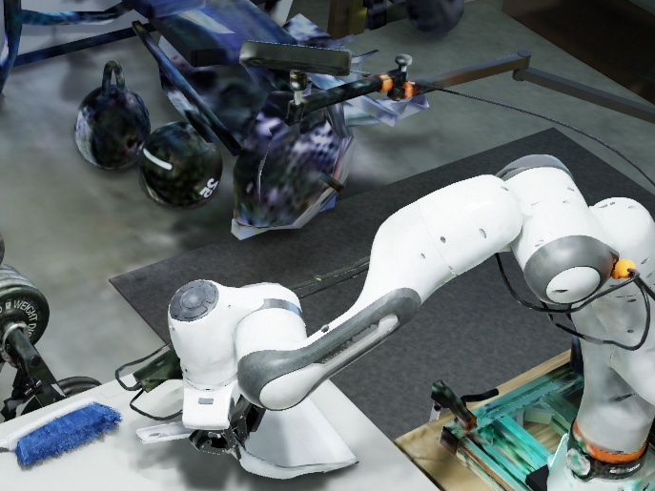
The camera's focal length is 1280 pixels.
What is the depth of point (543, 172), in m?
1.665
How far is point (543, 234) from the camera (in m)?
1.602
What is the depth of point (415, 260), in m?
1.603
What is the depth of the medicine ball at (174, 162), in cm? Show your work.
Physical size: about 25.9 cm
Edges: (145, 141), (214, 192)
Apparent size = sqrt((214 - 145)^2 + (192 - 141)^2) = 86 px
Depth = focal length * physical size / apparent size = 1280 * 25.9 / 86 = 385.5 cm
